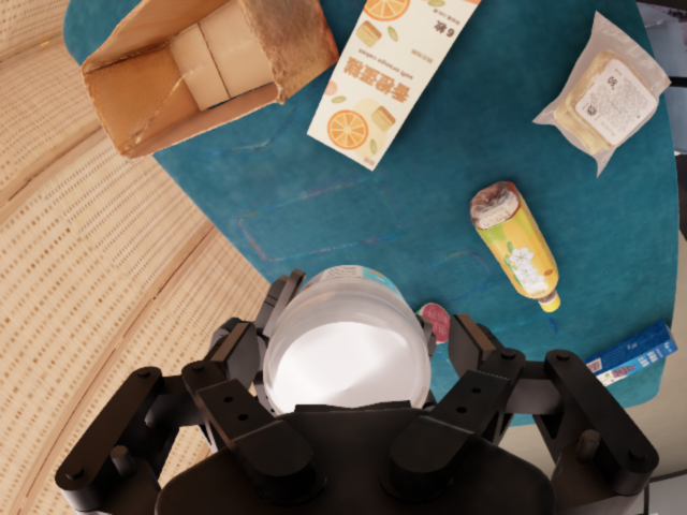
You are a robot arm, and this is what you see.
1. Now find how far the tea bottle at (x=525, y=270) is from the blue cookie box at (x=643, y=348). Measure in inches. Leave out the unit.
13.1
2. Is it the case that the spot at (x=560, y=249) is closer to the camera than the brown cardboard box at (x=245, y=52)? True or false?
false
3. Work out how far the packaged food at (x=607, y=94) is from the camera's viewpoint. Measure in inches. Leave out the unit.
8.7
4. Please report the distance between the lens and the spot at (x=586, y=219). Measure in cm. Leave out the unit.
36.2
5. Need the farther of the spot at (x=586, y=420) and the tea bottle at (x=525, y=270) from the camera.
tea bottle at (x=525, y=270)
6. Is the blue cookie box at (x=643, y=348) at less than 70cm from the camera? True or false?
true
